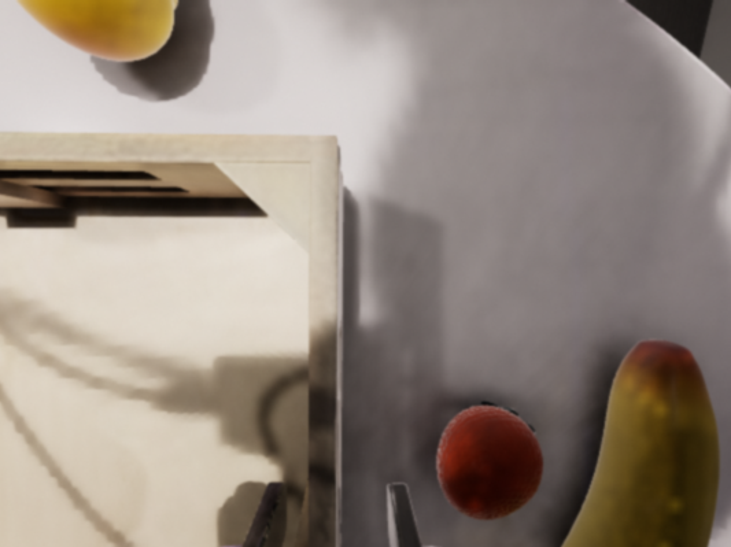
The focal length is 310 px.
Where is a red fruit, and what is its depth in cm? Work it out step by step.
Location: (490, 469)
Edge pixels: (436, 460), (542, 460)
Apparent span = 542 - 436 = 106 px
Physical span ≈ 4.0 cm
Distance = focal length × physical span / apparent span = 310 × 4.0 / 106 = 11.7 cm
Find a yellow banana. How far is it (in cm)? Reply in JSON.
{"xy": [635, 494], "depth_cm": 12.1}
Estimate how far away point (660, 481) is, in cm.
11.7
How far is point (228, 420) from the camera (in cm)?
14.2
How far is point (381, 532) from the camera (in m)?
0.150
